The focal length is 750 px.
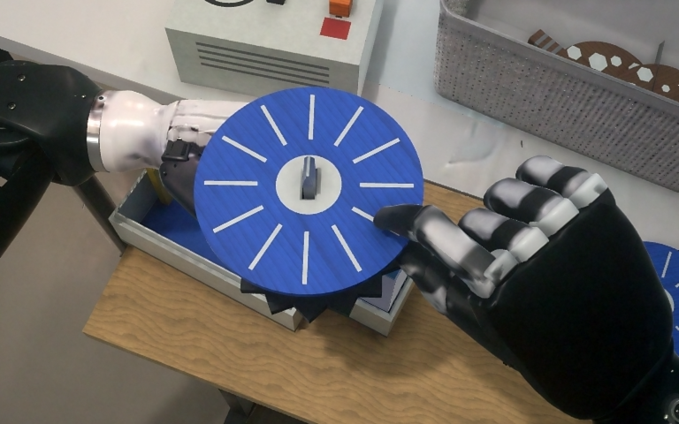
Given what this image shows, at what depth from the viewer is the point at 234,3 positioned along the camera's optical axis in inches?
25.96

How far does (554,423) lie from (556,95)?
0.877 feet

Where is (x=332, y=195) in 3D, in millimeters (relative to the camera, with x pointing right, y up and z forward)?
(-3, 8, 363)

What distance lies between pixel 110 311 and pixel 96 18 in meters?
0.31

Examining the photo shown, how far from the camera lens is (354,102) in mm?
384

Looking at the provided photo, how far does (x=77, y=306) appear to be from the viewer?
1.41m

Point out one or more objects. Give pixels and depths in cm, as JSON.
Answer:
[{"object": "disc", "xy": [367, 147], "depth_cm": 37.3}]

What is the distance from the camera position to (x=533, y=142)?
70.1 centimetres

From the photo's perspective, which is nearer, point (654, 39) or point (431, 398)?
point (431, 398)

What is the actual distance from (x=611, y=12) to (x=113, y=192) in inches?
41.79

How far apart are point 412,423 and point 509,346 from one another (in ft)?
0.99

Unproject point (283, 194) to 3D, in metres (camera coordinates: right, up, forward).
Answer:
(-0.027, 0.008, 0.363)

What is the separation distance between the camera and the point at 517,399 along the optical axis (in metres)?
0.60

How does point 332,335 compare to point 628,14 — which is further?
point 628,14

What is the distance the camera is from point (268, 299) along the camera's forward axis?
0.40m

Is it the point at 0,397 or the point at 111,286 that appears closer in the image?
the point at 111,286

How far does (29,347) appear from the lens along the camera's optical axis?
1375 mm

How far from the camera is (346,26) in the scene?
2.136 feet
